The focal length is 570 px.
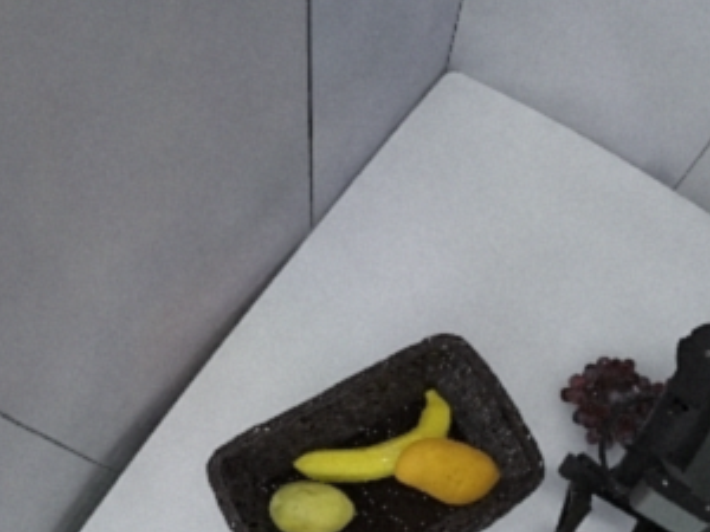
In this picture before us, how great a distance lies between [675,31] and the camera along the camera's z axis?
24.48 inches

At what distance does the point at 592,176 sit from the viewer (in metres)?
0.813

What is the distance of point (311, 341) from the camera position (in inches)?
26.08

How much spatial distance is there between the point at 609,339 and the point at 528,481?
270 millimetres

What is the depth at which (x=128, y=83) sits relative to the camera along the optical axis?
0.325 m

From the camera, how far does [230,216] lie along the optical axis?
0.538 metres

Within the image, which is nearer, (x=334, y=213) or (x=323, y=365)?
(x=323, y=365)

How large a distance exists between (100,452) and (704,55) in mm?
891

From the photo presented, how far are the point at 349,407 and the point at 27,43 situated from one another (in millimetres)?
445

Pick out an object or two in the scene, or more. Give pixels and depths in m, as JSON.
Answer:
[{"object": "yellow banana", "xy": [344, 462], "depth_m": 0.552}, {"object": "yellow orange mango", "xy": [446, 464], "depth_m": 0.524}, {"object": "pale yellow oval fruit", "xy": [313, 502], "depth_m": 0.508}]

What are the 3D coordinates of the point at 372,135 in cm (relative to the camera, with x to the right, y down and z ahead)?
(2.4, -18.0, 76.8)

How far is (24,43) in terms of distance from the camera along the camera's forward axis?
24.1cm

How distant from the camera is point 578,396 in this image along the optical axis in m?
0.601

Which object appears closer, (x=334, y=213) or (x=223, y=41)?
(x=223, y=41)

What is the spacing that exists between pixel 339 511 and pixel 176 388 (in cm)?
25.8

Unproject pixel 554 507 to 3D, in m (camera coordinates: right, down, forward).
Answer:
(0.228, 0.273, 0.576)

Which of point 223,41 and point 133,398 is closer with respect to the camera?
point 223,41

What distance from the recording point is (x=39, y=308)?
361 millimetres
